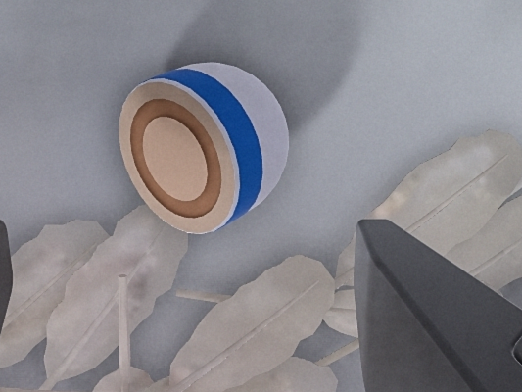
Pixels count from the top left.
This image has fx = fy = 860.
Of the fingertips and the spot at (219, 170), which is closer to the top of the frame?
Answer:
the spot at (219, 170)
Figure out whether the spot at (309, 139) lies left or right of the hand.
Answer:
right
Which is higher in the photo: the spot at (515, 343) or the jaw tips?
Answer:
the jaw tips
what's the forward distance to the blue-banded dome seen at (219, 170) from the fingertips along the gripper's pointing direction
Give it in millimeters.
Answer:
21
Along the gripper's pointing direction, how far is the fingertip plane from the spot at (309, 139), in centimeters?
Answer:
5.0
